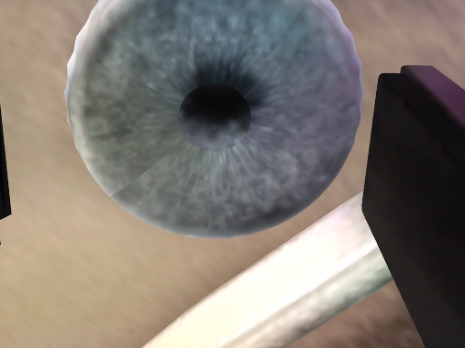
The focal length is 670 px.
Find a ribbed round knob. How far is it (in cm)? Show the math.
Pixel: (249, 101)
Endpoints: (67, 110), (362, 110)
Size in the image = 362 - 67 = 295 px
Real size: about 4.1 cm
Distance from the camera = focal length * real size / size in the image = 670 * 4.1 / 295 = 9.3 cm
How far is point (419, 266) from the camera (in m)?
0.065
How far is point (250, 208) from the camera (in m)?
0.098
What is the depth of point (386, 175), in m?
0.076
